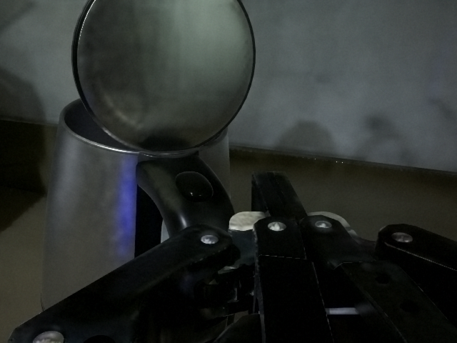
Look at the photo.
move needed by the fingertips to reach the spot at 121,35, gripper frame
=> Left 5.9 cm, up 4.7 cm and forward 8.0 cm
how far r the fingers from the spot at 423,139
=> ~34.8 cm
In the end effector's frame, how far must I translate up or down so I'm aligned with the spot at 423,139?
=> Down 7.4 cm
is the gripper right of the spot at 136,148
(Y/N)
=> Y
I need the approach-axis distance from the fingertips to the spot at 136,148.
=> ~8.0 cm
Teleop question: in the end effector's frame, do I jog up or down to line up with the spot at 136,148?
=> Down
